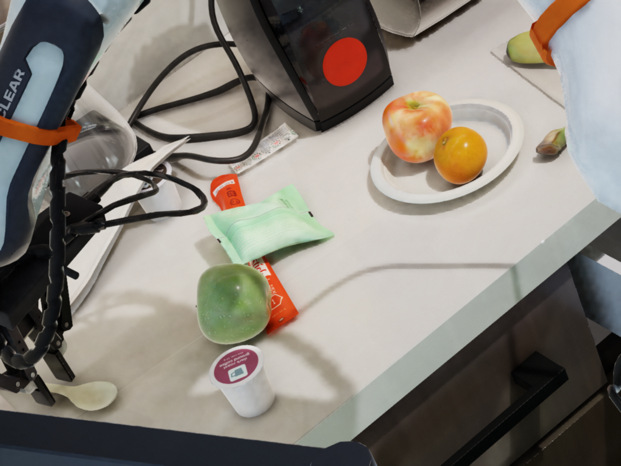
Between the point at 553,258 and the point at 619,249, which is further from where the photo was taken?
the point at 619,249

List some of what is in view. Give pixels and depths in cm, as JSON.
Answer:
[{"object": "orange", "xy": [459, 151], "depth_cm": 160.5}, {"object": "pale spoon", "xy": [95, 392], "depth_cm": 158.6}, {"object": "green apple", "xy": [233, 295], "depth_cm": 153.4}, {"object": "coffee pod", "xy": [239, 363], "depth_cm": 148.1}, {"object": "green packet", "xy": [250, 233], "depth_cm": 163.2}]

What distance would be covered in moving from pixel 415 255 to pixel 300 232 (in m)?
0.119

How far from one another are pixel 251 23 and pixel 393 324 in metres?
0.372

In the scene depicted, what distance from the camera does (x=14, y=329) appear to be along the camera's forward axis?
60.08 inches

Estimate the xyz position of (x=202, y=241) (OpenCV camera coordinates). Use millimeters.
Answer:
(-106, 8, 1709)

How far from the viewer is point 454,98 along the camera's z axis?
1.742m

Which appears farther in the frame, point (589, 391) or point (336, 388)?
point (589, 391)

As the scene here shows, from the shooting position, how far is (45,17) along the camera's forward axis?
1.214 m

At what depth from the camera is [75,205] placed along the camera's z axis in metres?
1.477

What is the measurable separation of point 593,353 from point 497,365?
12.2 centimetres

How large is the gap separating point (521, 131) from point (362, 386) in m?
0.316

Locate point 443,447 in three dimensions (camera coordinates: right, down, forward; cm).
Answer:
(12.0, 19.4, 157.9)

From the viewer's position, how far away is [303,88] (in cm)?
173.1

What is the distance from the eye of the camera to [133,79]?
1941mm

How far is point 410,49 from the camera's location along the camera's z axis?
183.6 cm

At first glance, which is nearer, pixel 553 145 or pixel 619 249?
pixel 553 145

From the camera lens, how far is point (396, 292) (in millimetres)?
1552
